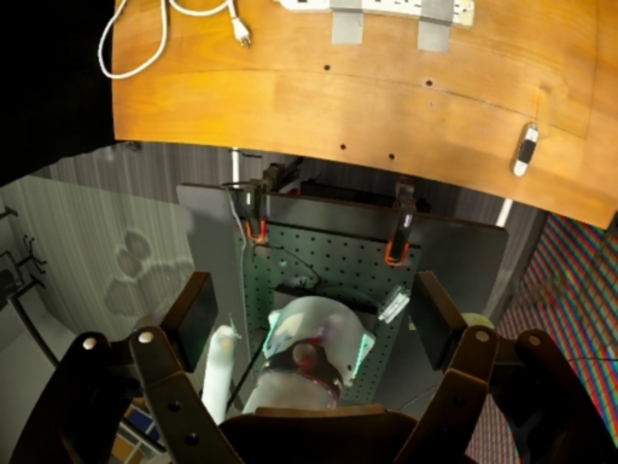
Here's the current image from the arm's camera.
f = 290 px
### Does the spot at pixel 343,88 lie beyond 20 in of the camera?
no

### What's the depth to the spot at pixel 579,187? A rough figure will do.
It's 35 cm away.

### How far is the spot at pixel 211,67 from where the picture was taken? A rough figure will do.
Its depth is about 45 cm.

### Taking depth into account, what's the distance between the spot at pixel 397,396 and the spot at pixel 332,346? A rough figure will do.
Just about 36 cm.

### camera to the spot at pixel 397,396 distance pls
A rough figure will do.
Looks like 59 cm.

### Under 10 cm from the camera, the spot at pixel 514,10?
no

